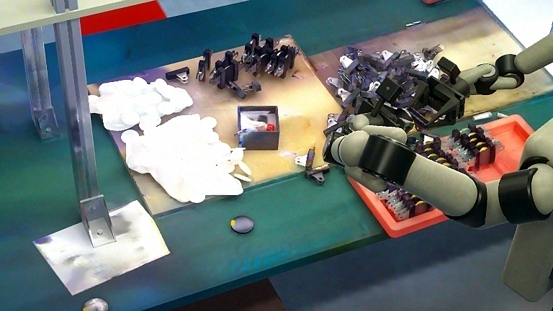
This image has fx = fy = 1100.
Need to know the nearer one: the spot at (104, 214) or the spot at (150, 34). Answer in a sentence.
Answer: Of the spot at (104, 214) and the spot at (150, 34), the shallower in depth is the spot at (104, 214).
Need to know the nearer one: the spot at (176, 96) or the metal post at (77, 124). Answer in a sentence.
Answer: Of the spot at (176, 96) and the metal post at (77, 124), the shallower in depth is the metal post at (77, 124).
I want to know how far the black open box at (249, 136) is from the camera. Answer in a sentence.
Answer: In camera coordinates, the black open box at (249, 136) has a depth of 2.57 m.
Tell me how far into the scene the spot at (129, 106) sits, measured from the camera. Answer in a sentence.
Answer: Judging by eye, the spot at (129, 106) is 2.64 m from the camera.
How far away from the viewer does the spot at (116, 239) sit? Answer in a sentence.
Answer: The estimated depth of the spot at (116, 239) from the camera is 2.40 m.
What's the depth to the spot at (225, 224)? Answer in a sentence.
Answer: The camera is separated from the spot at (225, 224) by 2.45 m.
